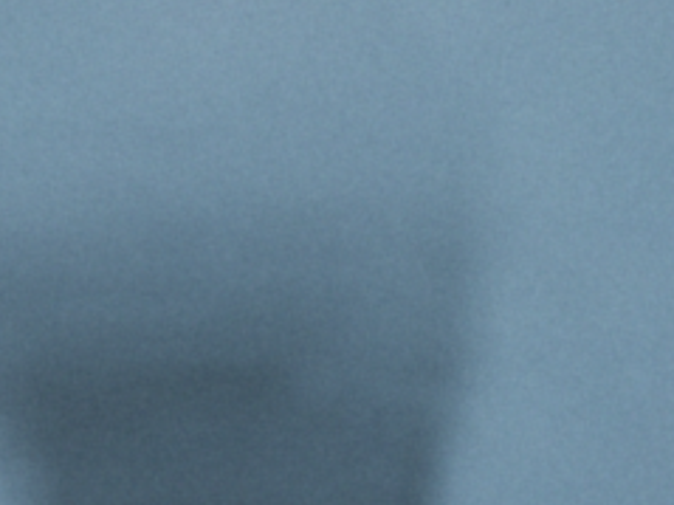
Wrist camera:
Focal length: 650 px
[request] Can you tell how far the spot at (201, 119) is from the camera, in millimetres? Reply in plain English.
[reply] It's 96 mm away.
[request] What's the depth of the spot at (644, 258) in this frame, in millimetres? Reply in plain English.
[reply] Roughly 119 mm.
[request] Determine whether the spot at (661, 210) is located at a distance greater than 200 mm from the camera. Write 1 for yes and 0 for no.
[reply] 0
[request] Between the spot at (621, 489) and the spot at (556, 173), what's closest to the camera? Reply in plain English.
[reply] The spot at (556, 173) is nearer.
